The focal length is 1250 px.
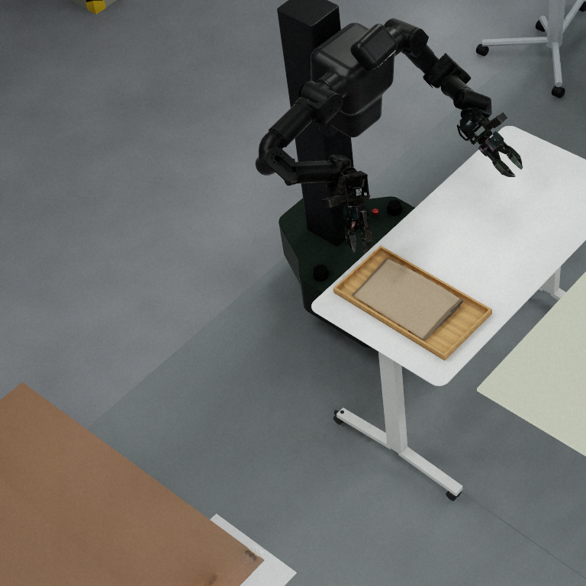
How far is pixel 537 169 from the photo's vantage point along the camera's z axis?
4.75 metres

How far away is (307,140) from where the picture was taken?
16.067 feet

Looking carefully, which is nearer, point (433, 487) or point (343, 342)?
point (433, 487)

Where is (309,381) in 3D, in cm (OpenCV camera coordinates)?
(6.8, 36.8, 519.2)

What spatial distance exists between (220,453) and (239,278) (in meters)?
0.94

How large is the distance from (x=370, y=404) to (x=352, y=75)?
4.627ft

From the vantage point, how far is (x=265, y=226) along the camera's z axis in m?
5.82

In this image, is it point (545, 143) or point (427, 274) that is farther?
point (545, 143)

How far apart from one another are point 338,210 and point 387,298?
0.84 m

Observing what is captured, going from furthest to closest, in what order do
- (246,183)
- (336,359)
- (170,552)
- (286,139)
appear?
(246,183) > (336,359) > (170,552) > (286,139)

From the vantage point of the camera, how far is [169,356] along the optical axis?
535.4cm

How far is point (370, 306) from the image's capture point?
4.37 m

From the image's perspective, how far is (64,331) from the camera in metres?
5.51

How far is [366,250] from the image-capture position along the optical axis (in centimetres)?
432.5

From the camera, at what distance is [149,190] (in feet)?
19.86

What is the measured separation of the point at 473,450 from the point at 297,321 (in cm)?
99.0

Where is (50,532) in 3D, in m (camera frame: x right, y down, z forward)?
(-0.932, 0.920, 4.825)
